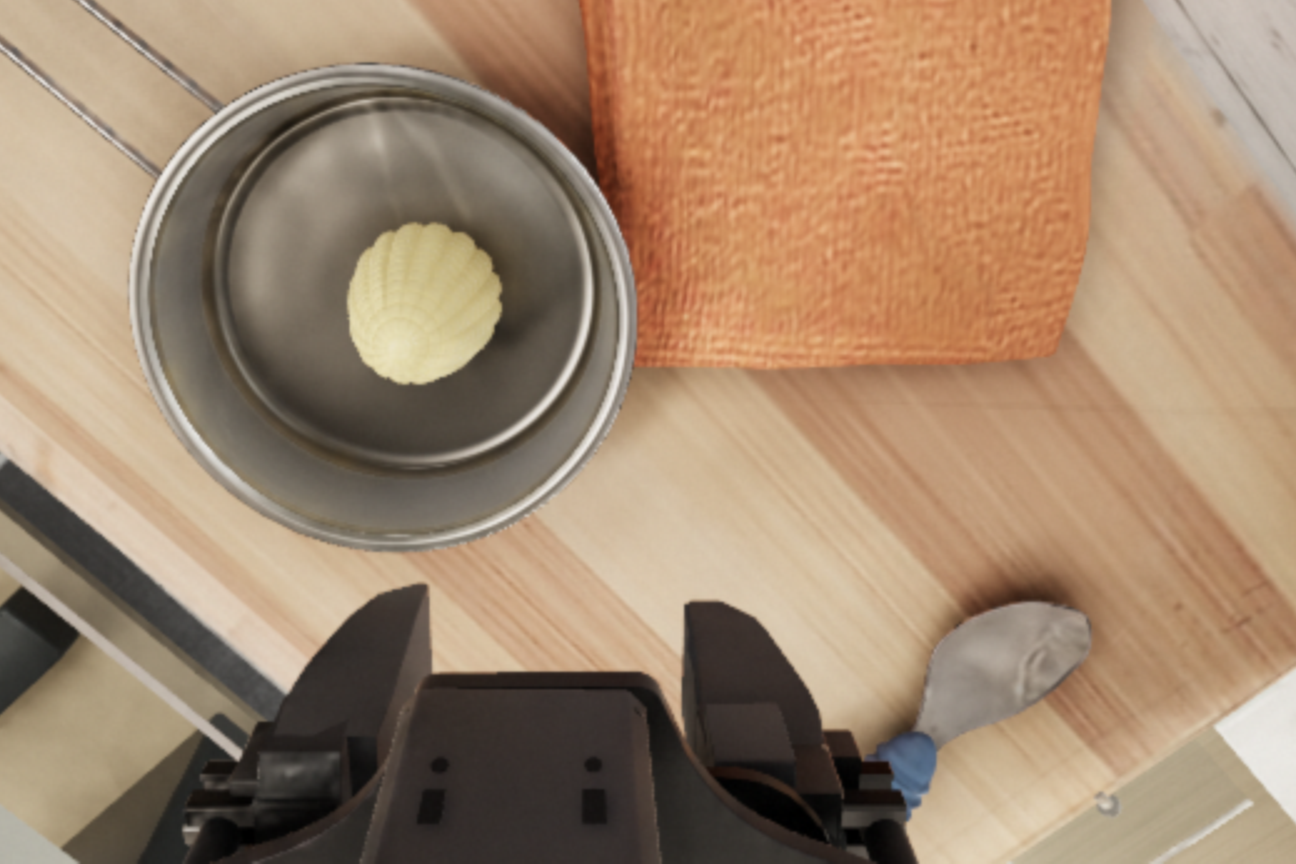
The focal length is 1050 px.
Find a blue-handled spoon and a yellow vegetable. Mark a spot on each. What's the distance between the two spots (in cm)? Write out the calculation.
Blue-handled spoon: at (960, 697), depth ~ 25.8 cm
Yellow vegetable: at (408, 333), depth ~ 18.8 cm
Gap across the image ~ 15.1 cm
Depth gap = 25.8 - 18.8 = 7.0 cm
Straight-line distance = sqrt(gap across the image**2 + depth gap**2) = sqrt(15.1**2 + 7.0**2) = 16.6 cm
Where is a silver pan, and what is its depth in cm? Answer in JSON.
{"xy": [318, 163], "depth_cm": 21.8}
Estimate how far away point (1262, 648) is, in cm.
25.8
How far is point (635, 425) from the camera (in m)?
0.239
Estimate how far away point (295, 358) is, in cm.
23.0
